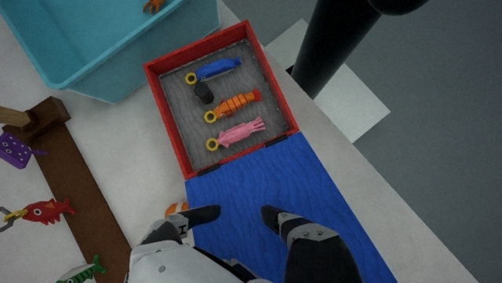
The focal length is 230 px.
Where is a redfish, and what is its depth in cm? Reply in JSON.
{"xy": [56, 209], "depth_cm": 27.4}
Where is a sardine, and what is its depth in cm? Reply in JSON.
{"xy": [201, 72], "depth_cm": 26.6}
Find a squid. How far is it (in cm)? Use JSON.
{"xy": [235, 132], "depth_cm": 25.2}
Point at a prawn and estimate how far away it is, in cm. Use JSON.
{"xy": [224, 108], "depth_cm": 25.6}
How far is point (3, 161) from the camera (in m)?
0.343
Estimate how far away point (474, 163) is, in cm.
98.7
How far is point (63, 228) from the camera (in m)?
0.322
